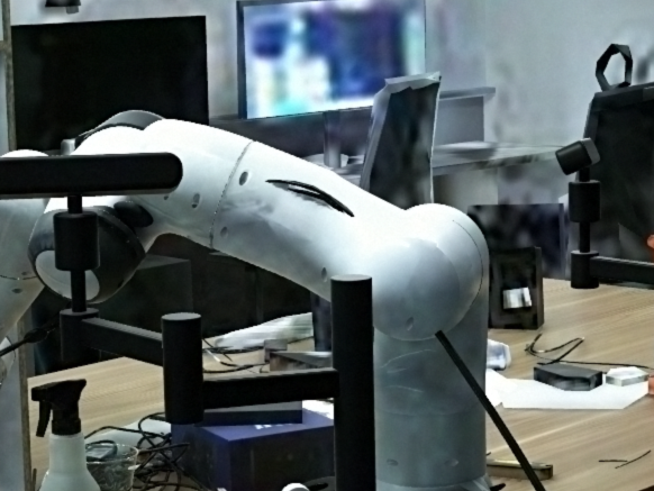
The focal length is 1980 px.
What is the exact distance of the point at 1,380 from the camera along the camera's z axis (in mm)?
2239

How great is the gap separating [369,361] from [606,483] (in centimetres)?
120.6

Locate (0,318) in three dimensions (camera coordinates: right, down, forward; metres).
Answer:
(-0.339, 0.076, 2.052)

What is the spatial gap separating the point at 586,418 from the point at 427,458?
1229mm

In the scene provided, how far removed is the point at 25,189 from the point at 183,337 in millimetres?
198

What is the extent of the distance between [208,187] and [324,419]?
0.91 meters

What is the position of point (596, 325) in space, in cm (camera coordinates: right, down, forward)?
(51.2, 15.2, 376.8)

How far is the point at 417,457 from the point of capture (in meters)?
1.83

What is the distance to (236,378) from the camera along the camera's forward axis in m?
1.50

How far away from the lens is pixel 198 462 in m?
2.68

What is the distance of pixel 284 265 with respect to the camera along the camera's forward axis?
6.034 feet

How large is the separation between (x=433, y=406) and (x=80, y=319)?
39.3 cm

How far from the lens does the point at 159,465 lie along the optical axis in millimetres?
2740

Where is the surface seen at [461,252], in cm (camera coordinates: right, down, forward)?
(12.0, 0.6, 177.6)

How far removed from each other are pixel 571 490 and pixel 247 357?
103.3cm

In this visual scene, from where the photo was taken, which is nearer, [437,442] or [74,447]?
[437,442]

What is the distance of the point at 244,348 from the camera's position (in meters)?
3.59

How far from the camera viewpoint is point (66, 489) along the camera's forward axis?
217.4 cm

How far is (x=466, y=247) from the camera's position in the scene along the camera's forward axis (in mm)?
1800

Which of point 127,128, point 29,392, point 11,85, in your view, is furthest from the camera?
point 29,392

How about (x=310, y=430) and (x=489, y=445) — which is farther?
(x=489, y=445)

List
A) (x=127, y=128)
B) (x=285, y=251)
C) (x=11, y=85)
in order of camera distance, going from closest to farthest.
(x=285, y=251), (x=127, y=128), (x=11, y=85)

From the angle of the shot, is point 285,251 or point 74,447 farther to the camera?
point 74,447
